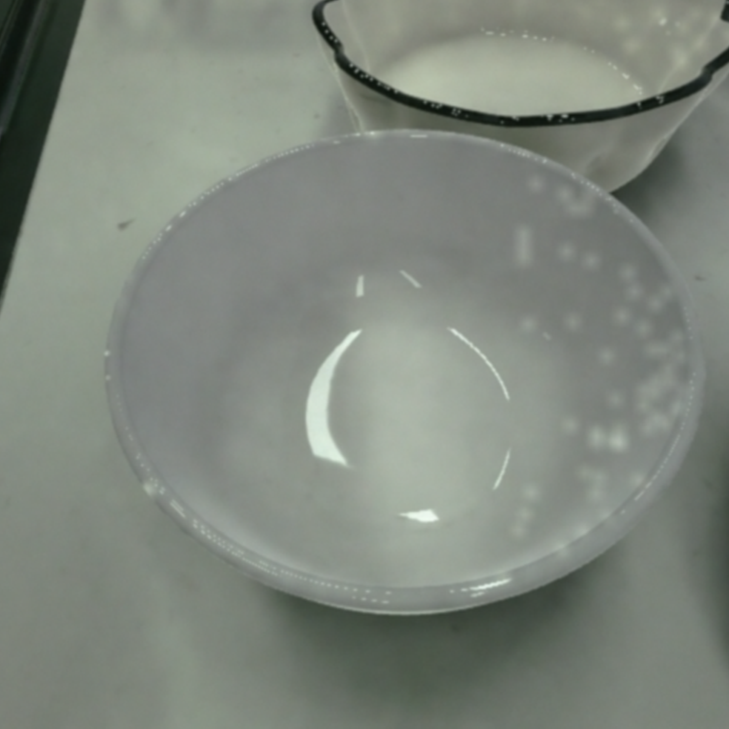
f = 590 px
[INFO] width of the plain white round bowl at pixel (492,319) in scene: 106 millimeters
